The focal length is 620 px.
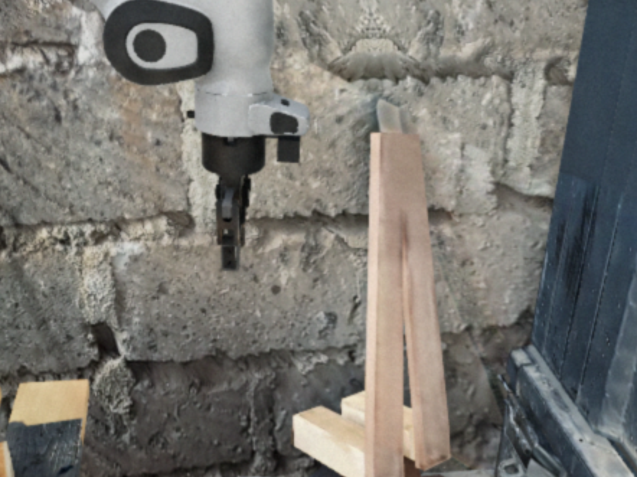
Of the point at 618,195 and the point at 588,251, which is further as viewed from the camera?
the point at 588,251

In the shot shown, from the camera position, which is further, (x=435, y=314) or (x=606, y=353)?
(x=435, y=314)

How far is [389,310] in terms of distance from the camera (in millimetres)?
861

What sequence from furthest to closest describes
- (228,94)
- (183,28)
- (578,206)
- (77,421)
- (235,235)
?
1. (578,206)
2. (77,421)
3. (235,235)
4. (228,94)
5. (183,28)

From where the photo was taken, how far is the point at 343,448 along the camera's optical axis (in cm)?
89.1

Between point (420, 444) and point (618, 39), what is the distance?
0.598 meters

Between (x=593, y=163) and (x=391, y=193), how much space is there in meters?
0.256

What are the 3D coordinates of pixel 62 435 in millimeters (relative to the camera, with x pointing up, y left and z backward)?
(-233, 302, -741)

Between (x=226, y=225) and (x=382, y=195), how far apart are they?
0.246 meters

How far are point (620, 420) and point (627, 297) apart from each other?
0.166 m

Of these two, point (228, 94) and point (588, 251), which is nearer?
point (228, 94)

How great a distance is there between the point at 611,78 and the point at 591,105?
51mm

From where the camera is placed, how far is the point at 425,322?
0.912 metres

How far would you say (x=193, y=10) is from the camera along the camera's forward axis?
0.611m

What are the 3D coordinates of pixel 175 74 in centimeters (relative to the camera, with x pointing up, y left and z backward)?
(16.7, 14.6, -62.4)

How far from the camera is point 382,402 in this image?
855 mm

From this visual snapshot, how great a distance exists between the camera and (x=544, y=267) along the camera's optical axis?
3.049 ft

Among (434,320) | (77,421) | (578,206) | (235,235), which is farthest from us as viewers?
(434,320)

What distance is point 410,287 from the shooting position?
2.922 feet

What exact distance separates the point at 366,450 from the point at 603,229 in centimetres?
41.7

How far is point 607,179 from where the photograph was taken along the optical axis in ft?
2.476

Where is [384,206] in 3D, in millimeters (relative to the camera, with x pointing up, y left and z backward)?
(44, -89, -850)

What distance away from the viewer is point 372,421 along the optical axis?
0.848 metres
